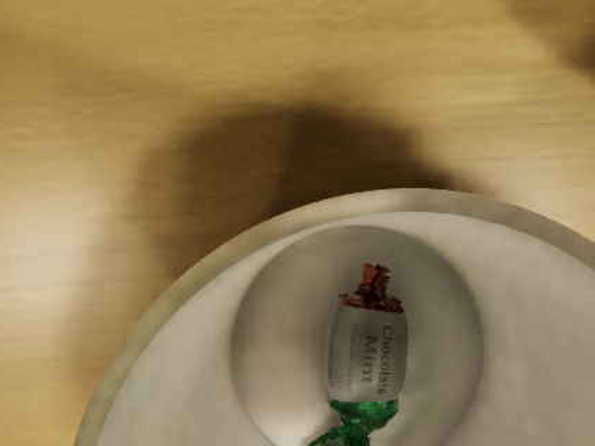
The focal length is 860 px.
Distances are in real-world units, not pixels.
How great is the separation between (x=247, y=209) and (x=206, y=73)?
3.5cm

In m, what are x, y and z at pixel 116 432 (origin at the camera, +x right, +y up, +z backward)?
(-0.025, -0.029, -0.119)

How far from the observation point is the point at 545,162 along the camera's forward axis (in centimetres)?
21.3

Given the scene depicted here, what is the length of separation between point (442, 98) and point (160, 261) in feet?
0.27

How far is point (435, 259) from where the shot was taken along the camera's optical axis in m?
0.21

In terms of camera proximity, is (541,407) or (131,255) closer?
(541,407)

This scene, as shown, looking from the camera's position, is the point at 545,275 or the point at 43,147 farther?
the point at 43,147

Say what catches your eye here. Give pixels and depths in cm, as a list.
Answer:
- wrapped mint (357, 402): 19.7 cm

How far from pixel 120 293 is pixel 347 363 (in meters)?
0.06

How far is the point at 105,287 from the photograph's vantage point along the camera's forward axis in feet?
0.71

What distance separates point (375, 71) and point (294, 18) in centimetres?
2.4

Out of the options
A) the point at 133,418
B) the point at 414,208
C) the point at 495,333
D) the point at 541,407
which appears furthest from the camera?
the point at 495,333

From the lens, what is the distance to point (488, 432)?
19.6cm

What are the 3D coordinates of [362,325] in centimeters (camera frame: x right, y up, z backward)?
(1.5, -2.3, -19.4)

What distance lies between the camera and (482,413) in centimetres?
20.3

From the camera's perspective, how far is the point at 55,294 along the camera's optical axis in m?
0.22

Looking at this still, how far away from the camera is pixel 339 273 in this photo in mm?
208

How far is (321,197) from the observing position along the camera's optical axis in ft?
0.70
